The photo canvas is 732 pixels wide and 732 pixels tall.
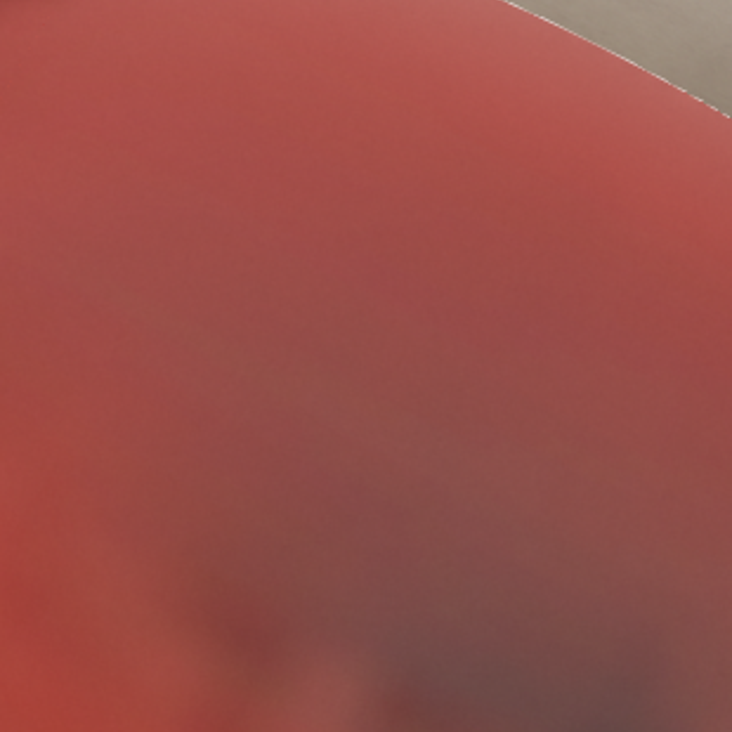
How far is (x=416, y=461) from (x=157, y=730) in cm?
2.9

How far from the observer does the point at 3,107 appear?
6.5cm

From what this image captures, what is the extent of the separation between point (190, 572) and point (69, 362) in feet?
0.065

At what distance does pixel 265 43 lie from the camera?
0.080 m

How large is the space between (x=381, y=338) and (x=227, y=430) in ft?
0.053

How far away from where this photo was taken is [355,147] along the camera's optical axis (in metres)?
0.073

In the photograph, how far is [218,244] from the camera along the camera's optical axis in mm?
61

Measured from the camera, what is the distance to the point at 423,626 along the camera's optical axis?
4.7cm

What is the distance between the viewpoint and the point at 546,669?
47 mm

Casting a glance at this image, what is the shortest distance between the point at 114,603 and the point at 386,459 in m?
0.024

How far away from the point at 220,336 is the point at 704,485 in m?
0.046

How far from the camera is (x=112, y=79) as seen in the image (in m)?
0.071

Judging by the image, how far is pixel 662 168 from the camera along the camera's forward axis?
3.33 inches

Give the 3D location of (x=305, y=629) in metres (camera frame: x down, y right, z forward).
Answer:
(0.018, -0.004, 0.045)

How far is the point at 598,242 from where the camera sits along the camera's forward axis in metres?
0.073

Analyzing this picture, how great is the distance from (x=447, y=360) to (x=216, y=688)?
1.32 inches

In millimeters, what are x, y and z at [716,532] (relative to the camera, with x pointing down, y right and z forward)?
(16, 32, 56)

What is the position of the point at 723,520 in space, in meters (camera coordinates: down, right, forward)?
(0.015, 0.033, 0.057)
